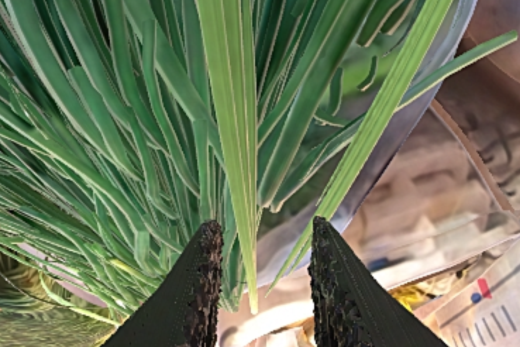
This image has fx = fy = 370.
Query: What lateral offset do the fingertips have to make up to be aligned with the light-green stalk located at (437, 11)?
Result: Close to 51 mm to the right.
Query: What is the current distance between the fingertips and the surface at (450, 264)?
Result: My estimate: 423 mm.
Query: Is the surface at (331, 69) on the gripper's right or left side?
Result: Easy: right.
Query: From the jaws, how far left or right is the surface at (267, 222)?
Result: 11 mm to the right to line up with the surface at (267, 222).
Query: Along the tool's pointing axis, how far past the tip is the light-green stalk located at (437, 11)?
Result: 32 mm more.
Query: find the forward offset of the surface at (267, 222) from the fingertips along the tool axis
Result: Close to 192 mm.
